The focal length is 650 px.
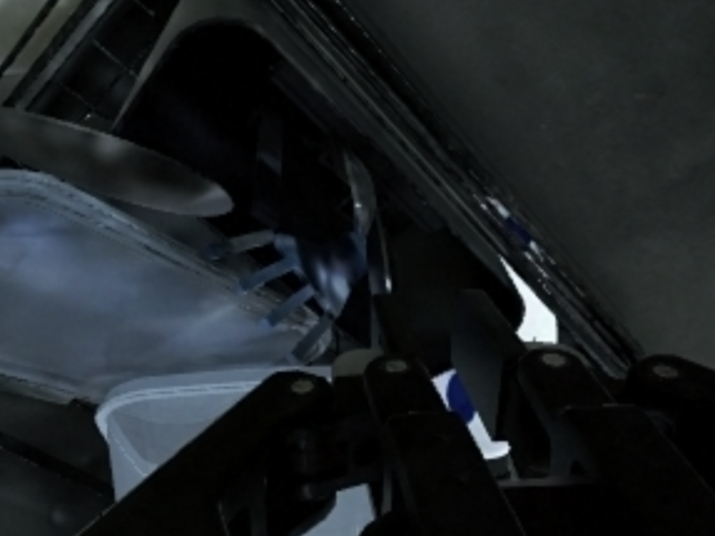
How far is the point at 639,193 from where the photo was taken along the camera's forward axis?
0.391m

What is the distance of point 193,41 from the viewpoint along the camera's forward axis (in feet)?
0.886

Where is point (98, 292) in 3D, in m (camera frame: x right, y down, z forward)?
(-0.118, 0.012, 0.280)

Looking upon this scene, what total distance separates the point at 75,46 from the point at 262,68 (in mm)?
81

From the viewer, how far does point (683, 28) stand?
32.8cm

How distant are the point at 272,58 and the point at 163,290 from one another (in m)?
0.111

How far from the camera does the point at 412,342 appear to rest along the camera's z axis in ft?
0.456

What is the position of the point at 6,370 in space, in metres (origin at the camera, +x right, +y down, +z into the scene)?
(-0.178, 0.053, 0.309)

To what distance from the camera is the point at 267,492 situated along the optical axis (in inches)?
4.81

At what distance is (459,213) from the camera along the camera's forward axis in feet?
0.793

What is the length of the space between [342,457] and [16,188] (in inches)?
6.68

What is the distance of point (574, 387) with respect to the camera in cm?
11.7

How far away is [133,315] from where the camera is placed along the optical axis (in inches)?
11.60

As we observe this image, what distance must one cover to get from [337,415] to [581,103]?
285 millimetres

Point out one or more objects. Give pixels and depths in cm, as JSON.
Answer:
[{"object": "utensil", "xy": [46, 135], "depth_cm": 13.3}]
